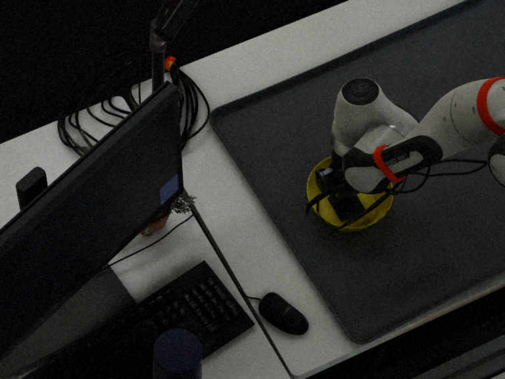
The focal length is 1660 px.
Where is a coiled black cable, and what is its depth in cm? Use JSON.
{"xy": [127, 67], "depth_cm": 356.8}
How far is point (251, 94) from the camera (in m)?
3.547
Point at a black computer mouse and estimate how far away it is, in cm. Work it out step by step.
Pixel: (277, 317)
Edge pixels: (261, 300), (307, 330)
Apparent size = √((307 - 261)² + (330 - 300)²) = 55 px
Physical size ≈ 10.9 cm
Distance from the camera = focal length · physical size / apparent size = 1660 · 10.9 / 55 = 329.0 cm
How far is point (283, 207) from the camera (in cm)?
343.2
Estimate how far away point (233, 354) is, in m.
3.245
